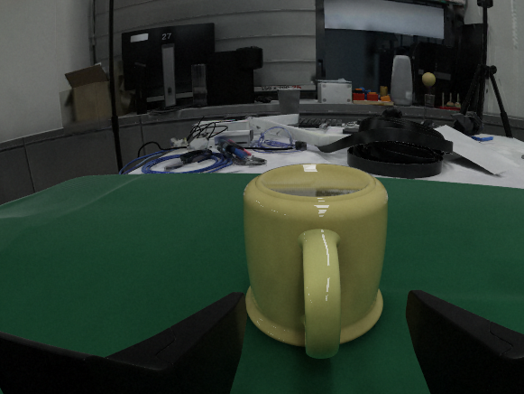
Query: The yellow mug near (313,305) — how wide is it in reality, in centimeters? Number only.
Result: 7.9
Query: What's the camera's distance to the white paper sheet near (482,157), in centimeters? Number only.
Result: 69.7
Query: The white paper sheet near (482,157) is how far from the black coiled strap near (394,153), in centimeters? Number only.
Result: 28.8
Query: Camera distance of the black coiled strap, in centimeters? Number only.
Result: 58.2
